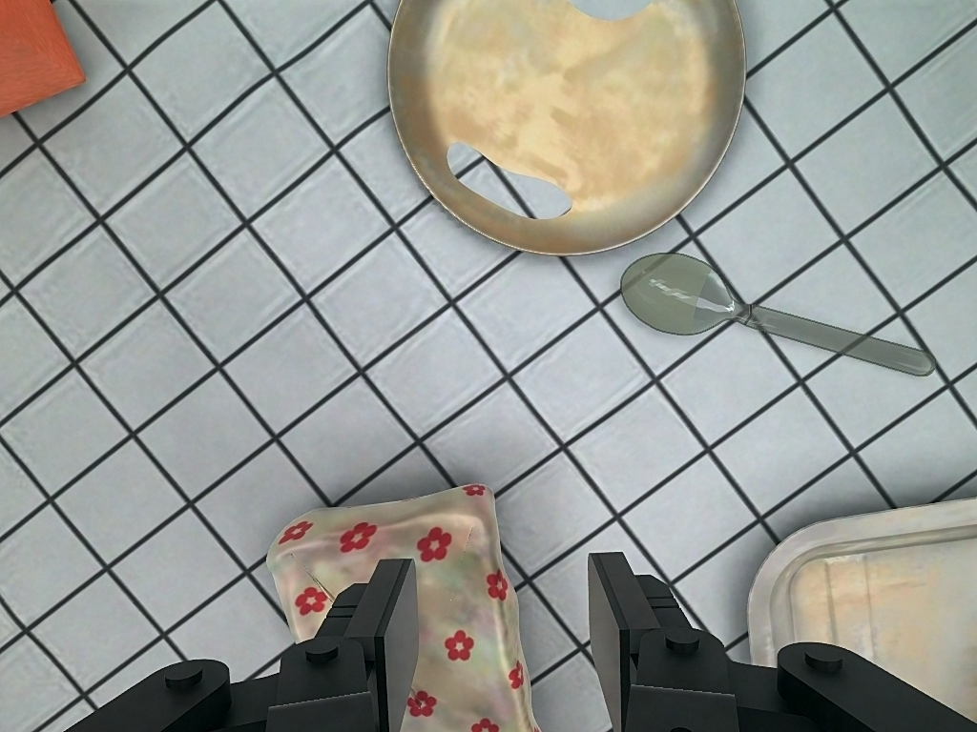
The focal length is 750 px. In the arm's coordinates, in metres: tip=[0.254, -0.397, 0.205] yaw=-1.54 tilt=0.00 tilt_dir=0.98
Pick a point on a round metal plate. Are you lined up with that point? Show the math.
Round metal plate: pixel (539, 101)
Spot straight below the gripper: (501, 441)
Error right in the picture ≈ 0.020 m
Error up in the picture ≈ 0.135 m
Picture right, in the arm's axes = (cos(yaw), sin(yaw)) = (cos(-1.54), sin(-1.54)) = (0.031, -1.000)
Picture up, in the arm's axes = (-sin(yaw), cos(yaw)) = (1.000, 0.031)
Move = error right × picture right + error up × picture up = 0.020 × (0.031, -1.000) + 0.135 × (1.000, 0.031) = (0.136, -0.016) m
Target = tip + move = (0.254, -0.397) + (0.136, -0.016) = (0.390, -0.413) m
Distance to move = √(0.136² + (-0.016)²) = 0.137 m
Lined up (within 0.02 m)? 0.137 ≥ 0.02, so no
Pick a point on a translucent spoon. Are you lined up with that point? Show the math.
Translucent spoon: pixel (665, 277)
Spot straight below the gripper: (501, 441)
Error right in the picture ≈ 0.068 m
Error up in the picture ≈ 0.065 m
Picture right, in the arm's axes = (cos(yaw), sin(yaw)) = (cos(-1.54), sin(-1.54)) = (0.031, -1.000)
Picture up, in the arm's axes = (-sin(yaw), cos(yaw)) = (1.000, 0.031)
Move = error right × picture right + error up × picture up = 0.068 × (0.031, -1.000) + 0.065 × (1.000, 0.031) = (0.067, -0.066) m
Target = tip + move = (0.254, -0.397) + (0.067, -0.066) = (0.321, -0.463) m
Distance to move = √(0.067² + (-0.066)²) = 0.094 m
Lined up (within 0.02 m)? 0.094 ≥ 0.02, so no
